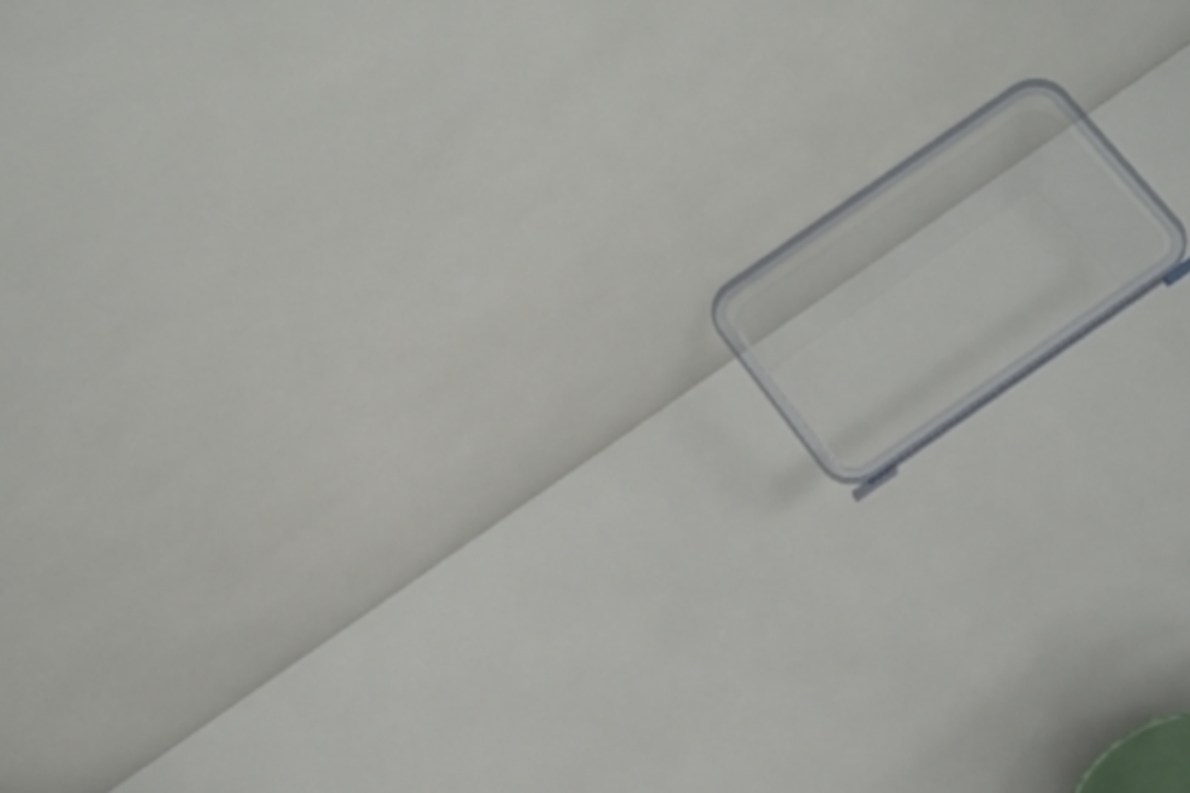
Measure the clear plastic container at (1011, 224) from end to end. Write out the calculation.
True size: about 18.7 cm
Edges: (773, 407), (1127, 162)
Size in the image = sqrt((1127 - 773)^2 + (407 - 162)^2) = 431 px
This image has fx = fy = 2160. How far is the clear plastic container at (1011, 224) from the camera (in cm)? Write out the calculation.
Distance from the camera = focal length * true size / size in the image = 2160 * 18.7 / 431 = 93.7 cm
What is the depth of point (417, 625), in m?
1.018
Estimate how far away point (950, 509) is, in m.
0.982
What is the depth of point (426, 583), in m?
1.023
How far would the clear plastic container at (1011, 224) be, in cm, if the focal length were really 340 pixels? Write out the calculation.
Distance from the camera = focal length * true size / size in the image = 340 * 18.7 / 431 = 14.8 cm
